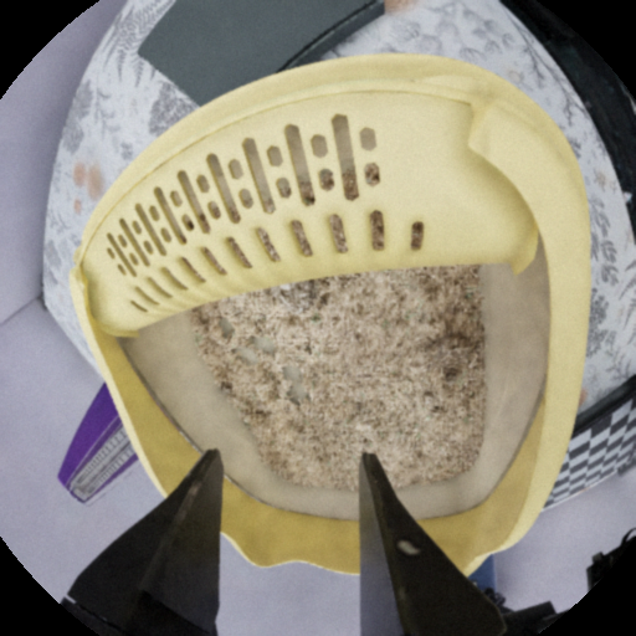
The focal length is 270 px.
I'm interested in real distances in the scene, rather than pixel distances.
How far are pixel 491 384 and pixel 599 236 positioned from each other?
0.496ft

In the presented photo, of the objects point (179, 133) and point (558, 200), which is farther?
point (179, 133)

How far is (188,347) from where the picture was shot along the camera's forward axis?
21.5cm

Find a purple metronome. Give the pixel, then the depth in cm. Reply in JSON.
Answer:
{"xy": [78, 450], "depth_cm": 18.3}

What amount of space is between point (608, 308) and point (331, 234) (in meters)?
0.262

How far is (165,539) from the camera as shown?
46 millimetres

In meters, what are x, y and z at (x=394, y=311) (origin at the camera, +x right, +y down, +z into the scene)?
(0.054, -0.005, 0.184)

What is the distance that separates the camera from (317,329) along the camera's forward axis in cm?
19.5

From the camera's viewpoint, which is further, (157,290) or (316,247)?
(157,290)

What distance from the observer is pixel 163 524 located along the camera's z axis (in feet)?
0.167

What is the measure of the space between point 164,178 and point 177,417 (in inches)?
7.73

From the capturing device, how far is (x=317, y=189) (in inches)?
2.71

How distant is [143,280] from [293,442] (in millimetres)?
238

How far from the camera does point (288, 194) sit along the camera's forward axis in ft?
0.514

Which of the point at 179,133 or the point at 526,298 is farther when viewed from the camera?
the point at 526,298

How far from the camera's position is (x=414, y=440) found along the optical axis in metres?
0.228

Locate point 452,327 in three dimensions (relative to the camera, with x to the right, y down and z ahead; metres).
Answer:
(0.095, 0.007, 0.170)

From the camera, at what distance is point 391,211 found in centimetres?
6.9
